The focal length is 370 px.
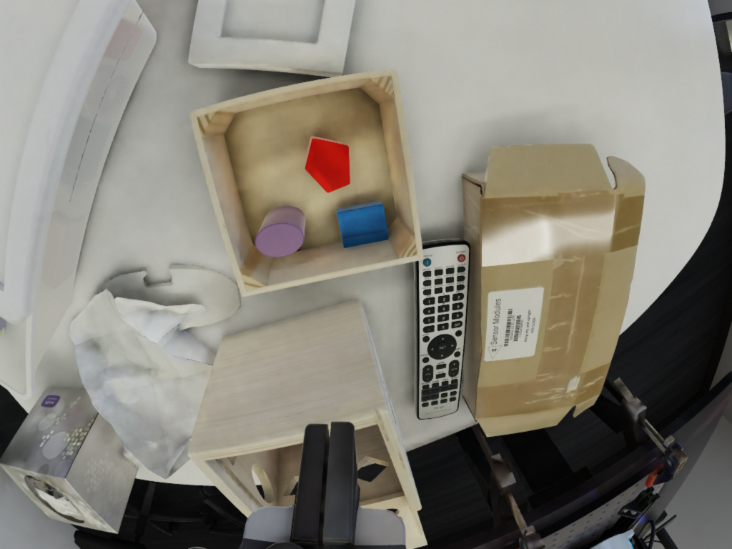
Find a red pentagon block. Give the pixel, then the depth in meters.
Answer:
[330,169], 0.226 meters

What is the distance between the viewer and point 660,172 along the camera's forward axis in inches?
12.72

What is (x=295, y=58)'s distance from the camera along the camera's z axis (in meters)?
0.218

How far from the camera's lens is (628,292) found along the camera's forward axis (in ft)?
0.954

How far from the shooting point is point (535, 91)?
0.273 meters

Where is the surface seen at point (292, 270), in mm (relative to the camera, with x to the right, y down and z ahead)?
(-54, -3, 265)

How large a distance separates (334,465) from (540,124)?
1.051ft

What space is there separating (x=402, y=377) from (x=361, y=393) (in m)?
0.167

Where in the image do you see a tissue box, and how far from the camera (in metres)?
(95,472), 0.269 metres

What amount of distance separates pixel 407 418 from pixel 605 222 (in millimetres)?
303

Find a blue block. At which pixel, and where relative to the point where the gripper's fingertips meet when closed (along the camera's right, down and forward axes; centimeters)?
(374, 227), offset (1.7, -8.8, 17.7)

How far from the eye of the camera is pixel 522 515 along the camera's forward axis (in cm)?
31.4

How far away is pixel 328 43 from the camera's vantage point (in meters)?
0.216

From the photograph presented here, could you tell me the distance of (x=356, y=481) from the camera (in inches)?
3.30

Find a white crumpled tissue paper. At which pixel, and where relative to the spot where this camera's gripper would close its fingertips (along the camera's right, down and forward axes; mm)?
(137, 367), offset (-223, 44, 209)

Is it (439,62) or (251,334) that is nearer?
(439,62)

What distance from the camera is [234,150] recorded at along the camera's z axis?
260mm

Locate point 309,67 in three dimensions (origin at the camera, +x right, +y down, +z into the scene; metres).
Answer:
(-0.039, -0.142, 0.222)

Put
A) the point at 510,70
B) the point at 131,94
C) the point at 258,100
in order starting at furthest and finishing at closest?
the point at 510,70
the point at 131,94
the point at 258,100

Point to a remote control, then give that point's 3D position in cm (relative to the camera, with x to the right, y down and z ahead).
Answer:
[442,310], at (6.9, 3.3, 32.3)

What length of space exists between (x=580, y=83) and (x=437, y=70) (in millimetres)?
147

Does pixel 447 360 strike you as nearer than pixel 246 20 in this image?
No
